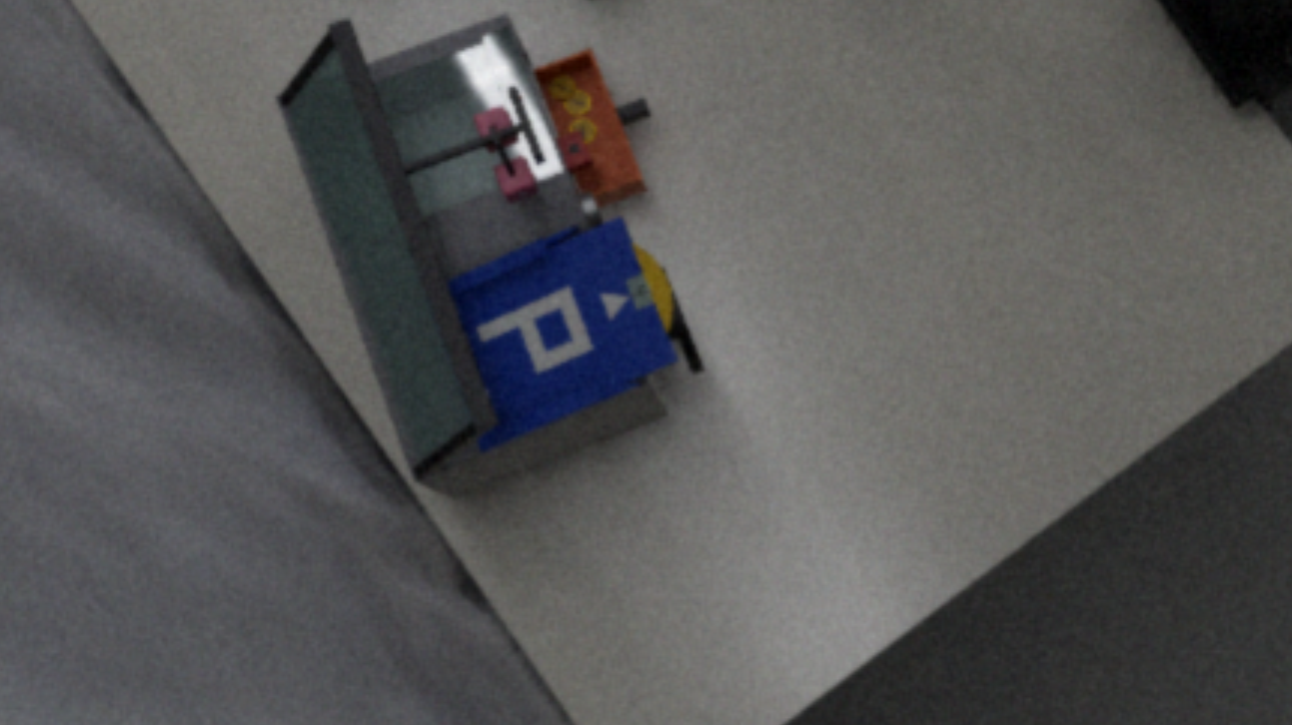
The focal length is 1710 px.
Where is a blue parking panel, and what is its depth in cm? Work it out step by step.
Location: (547, 325)
Edges: (545, 257), (596, 382)
Size in the image = √((596 − 545)² + (382 − 257)²) = 135 px
Physical size ≈ 9.3 cm
Distance from the camera = focal length × physical size ÷ size in the image = 1710 × 9.3 ÷ 135 = 117.8 cm
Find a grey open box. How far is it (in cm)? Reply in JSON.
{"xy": [379, 196], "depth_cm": 112.1}
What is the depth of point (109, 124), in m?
1.14
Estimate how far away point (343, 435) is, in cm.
119.0
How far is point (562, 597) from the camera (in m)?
1.25
